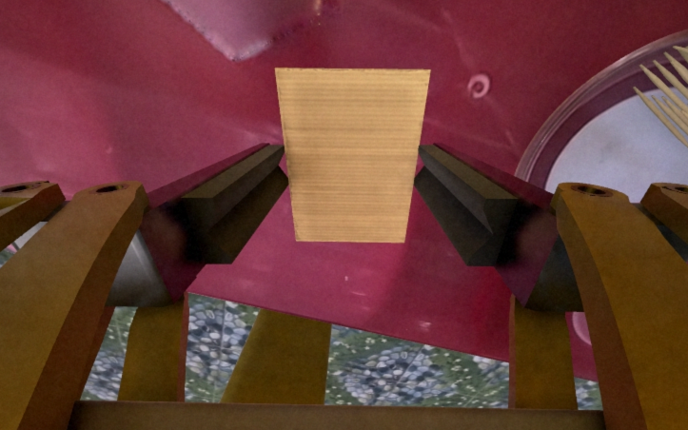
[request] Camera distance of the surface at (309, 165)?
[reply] From where the picture was taken, the surface at (309, 165) is about 12.0 centimeters away.
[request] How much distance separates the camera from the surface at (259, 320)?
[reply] The surface at (259, 320) appears at a camera distance of 46.1 centimeters.
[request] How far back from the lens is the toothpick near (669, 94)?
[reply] The camera sees the toothpick near (669, 94) at a depth of 12.1 centimeters.
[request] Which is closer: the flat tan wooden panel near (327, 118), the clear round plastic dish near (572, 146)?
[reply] Comparing the flat tan wooden panel near (327, 118) with the clear round plastic dish near (572, 146), the nearer to the camera is the flat tan wooden panel.
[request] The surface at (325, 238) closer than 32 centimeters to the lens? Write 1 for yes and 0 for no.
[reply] 1
